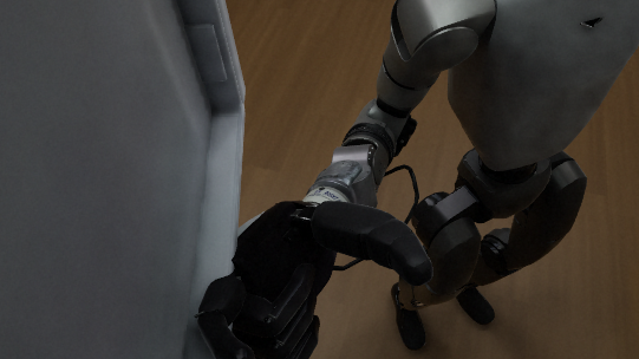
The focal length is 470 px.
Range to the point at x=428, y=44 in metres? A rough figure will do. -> 0.5
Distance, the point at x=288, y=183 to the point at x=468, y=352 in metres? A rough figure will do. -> 0.8
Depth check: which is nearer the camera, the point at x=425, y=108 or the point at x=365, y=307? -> point at x=365, y=307
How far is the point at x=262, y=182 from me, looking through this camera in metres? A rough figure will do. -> 1.7
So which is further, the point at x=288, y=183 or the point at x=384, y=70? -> point at x=288, y=183
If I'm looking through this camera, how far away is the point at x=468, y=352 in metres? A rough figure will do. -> 1.3
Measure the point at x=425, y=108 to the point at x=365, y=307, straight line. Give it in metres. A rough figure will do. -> 0.9
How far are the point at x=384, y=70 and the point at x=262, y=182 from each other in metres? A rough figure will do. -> 1.2
